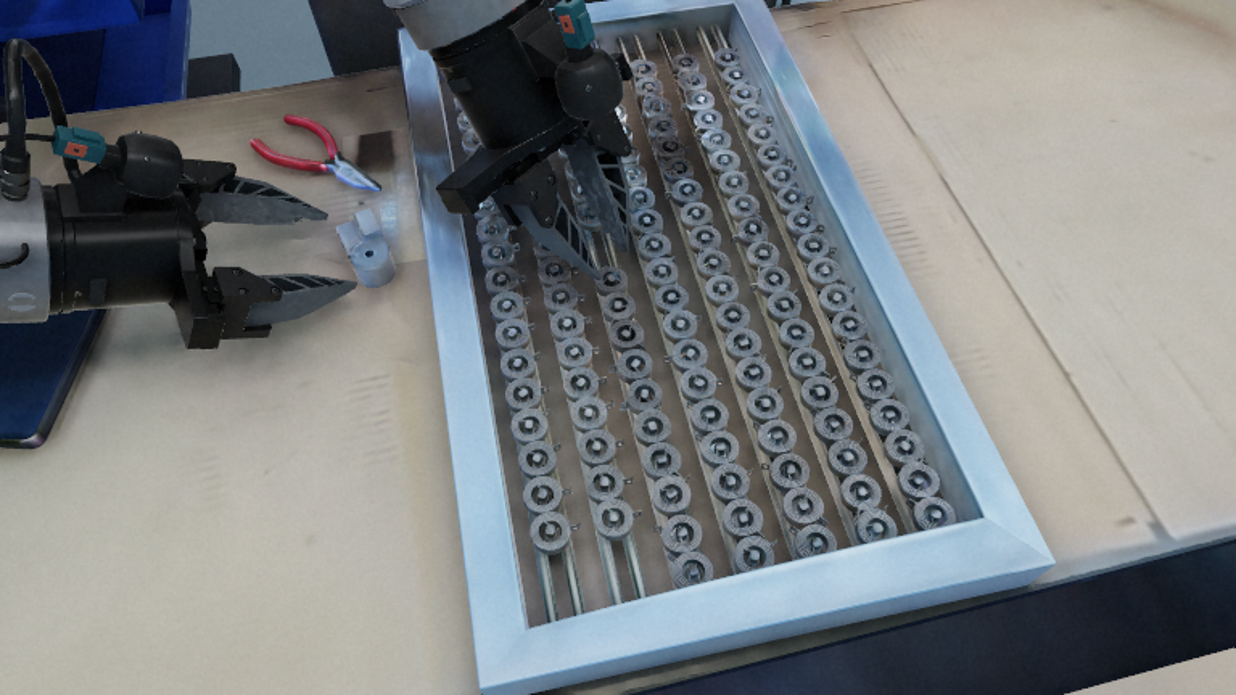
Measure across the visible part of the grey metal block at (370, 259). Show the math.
Actual size ≈ 5.0 cm
Endpoints: (354, 220), (382, 286)
Size in the image = sqrt((382 - 354)^2 + (286 - 220)^2) = 72 px
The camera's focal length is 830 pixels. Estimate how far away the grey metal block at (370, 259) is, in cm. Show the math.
Distance = focal length * actual size / size in the image = 830 * 5.0 / 72 = 57.6 cm
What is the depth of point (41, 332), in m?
0.53
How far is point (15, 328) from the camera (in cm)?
52.7
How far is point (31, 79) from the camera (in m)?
1.07
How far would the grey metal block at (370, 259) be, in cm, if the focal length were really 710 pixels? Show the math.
Distance = focal length * actual size / size in the image = 710 * 5.0 / 72 = 49.3 cm
